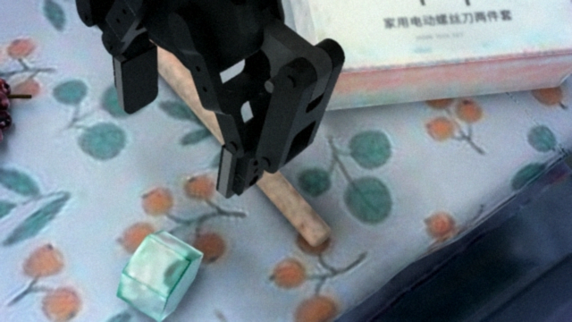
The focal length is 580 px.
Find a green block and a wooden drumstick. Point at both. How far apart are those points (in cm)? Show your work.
Green block: at (147, 308), depth: about 33.3 cm
Wooden drumstick: at (311, 225), depth: about 37.5 cm
Offset across the image: about 10.6 cm
Depth offset = 37.5 - 33.3 = 4.2 cm
Straight-line distance = sqrt(offset across the image^2 + depth offset^2) = sqrt(10.6^2 + 4.2^2) = 11.4 cm
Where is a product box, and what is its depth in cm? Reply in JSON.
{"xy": [392, 88], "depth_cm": 41.7}
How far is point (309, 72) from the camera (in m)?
0.200
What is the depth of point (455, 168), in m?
0.422
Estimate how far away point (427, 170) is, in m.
0.419
